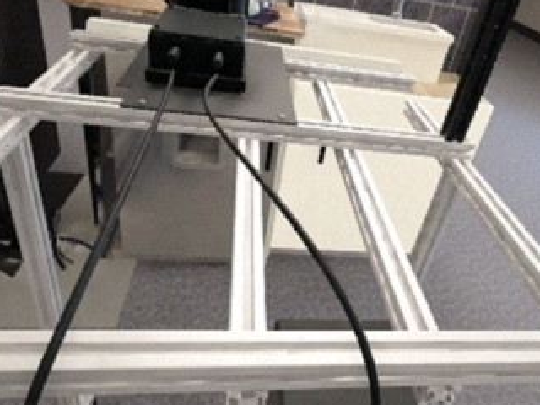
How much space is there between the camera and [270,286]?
41.79 inches

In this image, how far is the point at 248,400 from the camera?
0.22 meters

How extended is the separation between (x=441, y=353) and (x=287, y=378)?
80 mm

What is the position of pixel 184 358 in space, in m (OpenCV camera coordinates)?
(-0.037, 0.070, 0.204)

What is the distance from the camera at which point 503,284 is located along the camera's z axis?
1146mm

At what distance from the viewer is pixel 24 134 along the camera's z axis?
1.352 feet

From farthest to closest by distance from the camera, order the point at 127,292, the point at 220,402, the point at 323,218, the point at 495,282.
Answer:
1. the point at 495,282
2. the point at 323,218
3. the point at 127,292
4. the point at 220,402

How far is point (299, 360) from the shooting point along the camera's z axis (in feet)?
0.68

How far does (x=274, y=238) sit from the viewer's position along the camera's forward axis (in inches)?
43.60

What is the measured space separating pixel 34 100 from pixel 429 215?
16.48 inches

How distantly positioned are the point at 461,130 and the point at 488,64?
2.82 inches

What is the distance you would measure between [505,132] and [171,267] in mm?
1822

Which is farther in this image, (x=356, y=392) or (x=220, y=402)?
(x=220, y=402)

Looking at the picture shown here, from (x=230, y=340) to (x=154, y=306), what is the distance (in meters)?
0.82

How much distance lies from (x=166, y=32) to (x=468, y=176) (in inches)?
12.94

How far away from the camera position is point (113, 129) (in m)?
0.86

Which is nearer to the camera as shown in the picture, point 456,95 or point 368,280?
point 456,95

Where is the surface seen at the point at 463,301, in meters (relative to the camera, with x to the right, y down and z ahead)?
(0.510, 0.257, 1.080)

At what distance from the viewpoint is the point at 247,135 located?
1.369 ft

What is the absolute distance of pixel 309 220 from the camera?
1076 millimetres

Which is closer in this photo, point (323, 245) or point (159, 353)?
point (159, 353)

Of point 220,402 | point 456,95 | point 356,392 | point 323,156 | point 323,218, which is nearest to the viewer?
point 456,95

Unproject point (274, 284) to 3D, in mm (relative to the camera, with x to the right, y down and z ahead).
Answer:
(18, 198, 1067)
